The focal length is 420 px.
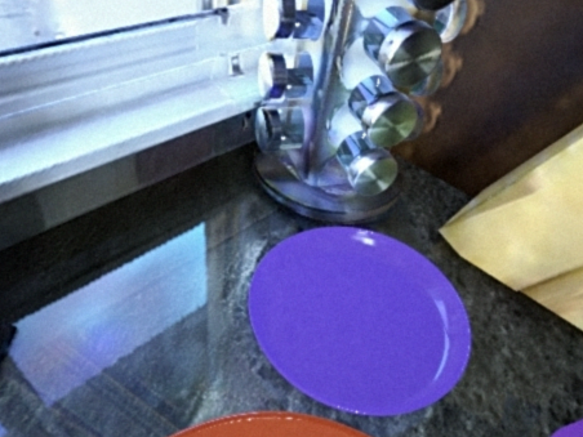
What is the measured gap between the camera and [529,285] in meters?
0.394

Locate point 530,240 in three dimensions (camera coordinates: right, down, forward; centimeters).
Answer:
(20.9, 2.2, 37.5)

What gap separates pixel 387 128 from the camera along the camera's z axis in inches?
14.62

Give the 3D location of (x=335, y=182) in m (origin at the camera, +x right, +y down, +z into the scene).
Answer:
(0.048, -0.037, 0.464)

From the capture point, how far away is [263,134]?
437mm

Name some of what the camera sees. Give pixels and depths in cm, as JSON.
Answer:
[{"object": "wooden knife block", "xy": [551, 232], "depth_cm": 36.0}, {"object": "purple plate", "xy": [387, 359], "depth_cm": 33.5}]

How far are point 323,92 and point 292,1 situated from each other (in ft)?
0.254

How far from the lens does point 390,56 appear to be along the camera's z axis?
1.068 ft

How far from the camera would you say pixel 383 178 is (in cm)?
41.3

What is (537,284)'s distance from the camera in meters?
0.391

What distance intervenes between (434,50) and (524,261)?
0.668 feet

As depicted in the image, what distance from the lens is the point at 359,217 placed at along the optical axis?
0.451m

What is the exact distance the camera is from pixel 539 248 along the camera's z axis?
37.2cm
